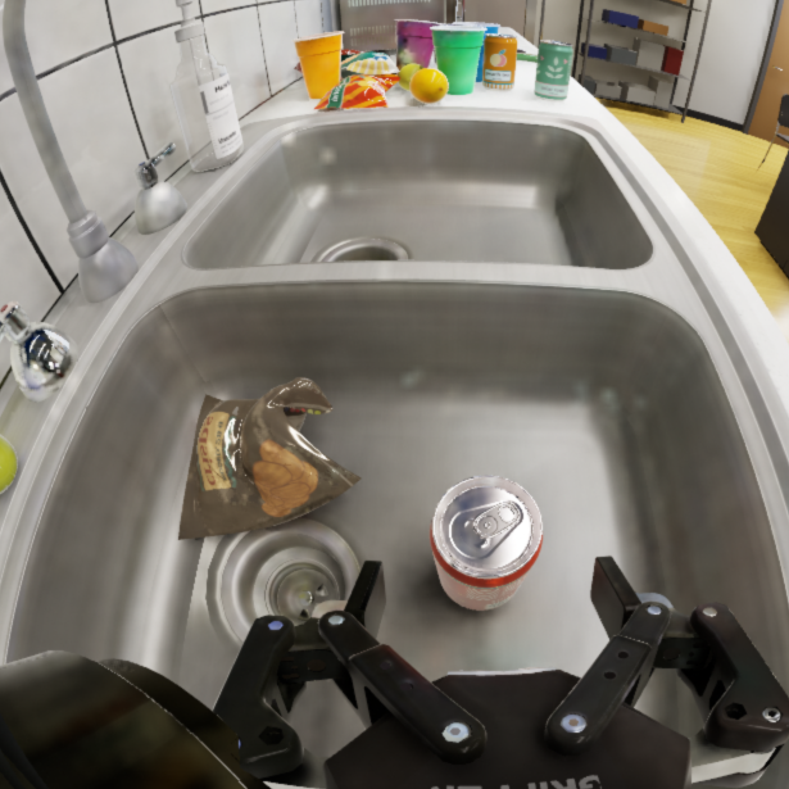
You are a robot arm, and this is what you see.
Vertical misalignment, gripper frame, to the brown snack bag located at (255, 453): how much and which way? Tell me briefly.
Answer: Jog 2.0 centimeters up.
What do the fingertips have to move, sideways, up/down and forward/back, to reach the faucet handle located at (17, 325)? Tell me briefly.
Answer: Looks like 30.6 centimeters left, 11.6 centimeters up and 1.4 centimeters forward.
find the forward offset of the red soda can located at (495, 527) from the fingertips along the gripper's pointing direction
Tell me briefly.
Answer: 2.7 centimeters along the approach axis.
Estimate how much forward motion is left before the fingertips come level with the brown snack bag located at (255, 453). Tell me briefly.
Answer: 9.4 centimeters forward.
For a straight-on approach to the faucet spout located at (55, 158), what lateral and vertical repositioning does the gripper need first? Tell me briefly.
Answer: 30.7 centimeters left and 24.0 centimeters up should do it.
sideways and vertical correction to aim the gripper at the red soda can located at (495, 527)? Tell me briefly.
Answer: Roughly 0.5 centimeters right and 0.6 centimeters up.
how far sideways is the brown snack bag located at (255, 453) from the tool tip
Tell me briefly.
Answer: Just about 14.9 centimeters left.
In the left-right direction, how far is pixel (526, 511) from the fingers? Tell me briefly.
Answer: 2.1 centimeters right, approximately.
